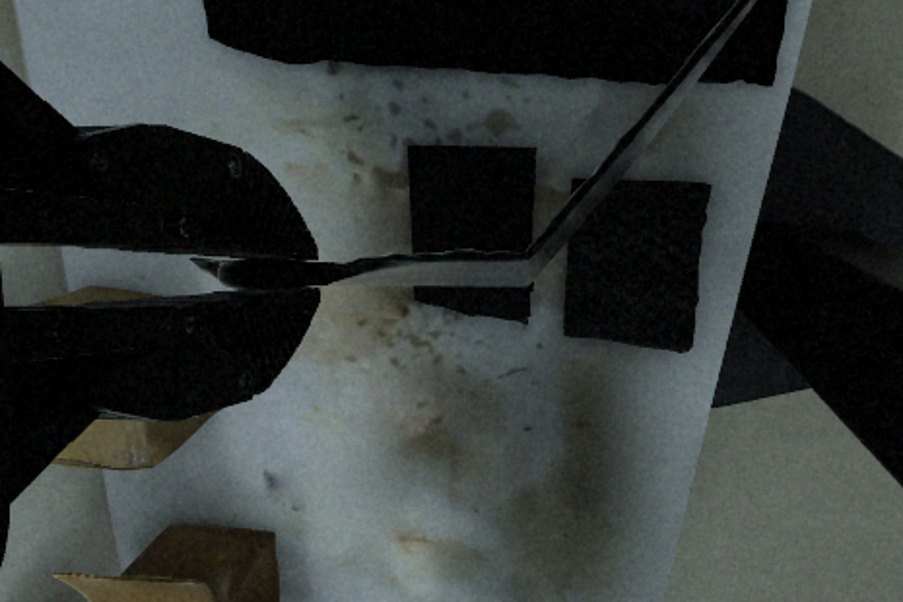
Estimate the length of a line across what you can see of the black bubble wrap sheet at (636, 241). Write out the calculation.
Real size ≈ 13.1 cm
Edge pixels: (624, 343), (644, 180)
Apparent size = √((644 - 624)² + (343 - 180)²) = 164 px
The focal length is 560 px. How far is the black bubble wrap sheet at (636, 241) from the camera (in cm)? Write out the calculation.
Depth = focal length · real size / apparent size = 560 · 13.1 / 164 = 44.7 cm
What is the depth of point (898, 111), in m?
1.058
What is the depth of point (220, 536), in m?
0.586
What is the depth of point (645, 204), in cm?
43.2
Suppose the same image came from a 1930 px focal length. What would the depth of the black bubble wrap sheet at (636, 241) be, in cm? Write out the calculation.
Depth = focal length · real size / apparent size = 1930 · 13.1 / 164 = 154.2 cm
